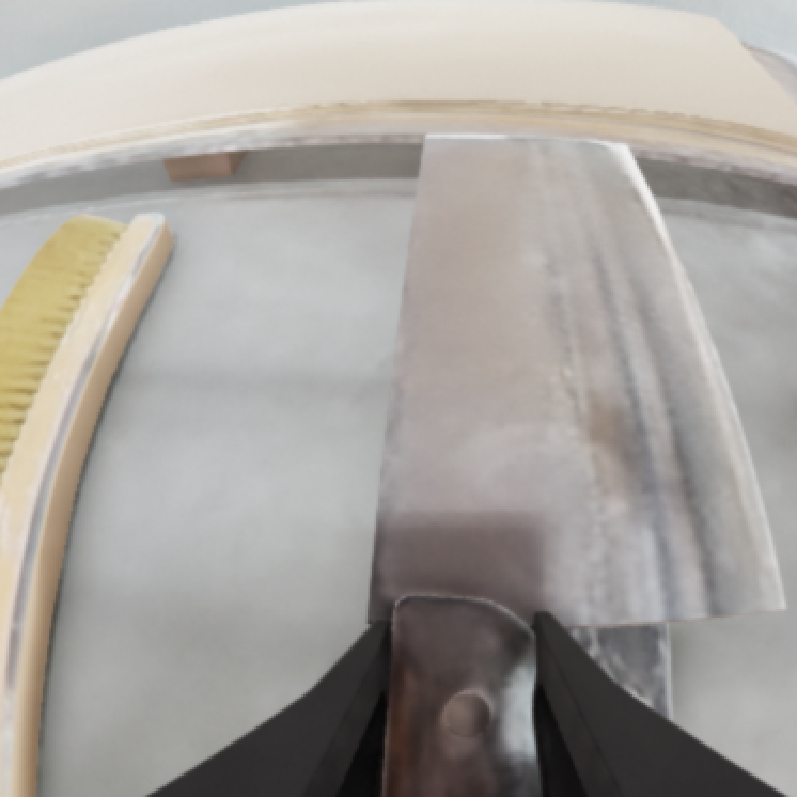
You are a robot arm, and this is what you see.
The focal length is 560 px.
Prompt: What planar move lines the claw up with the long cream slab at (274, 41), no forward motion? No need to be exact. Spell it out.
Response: left by fifteen centimetres; up by twenty-two centimetres

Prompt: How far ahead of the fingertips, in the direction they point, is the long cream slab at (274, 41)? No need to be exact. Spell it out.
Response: thirty-five centimetres

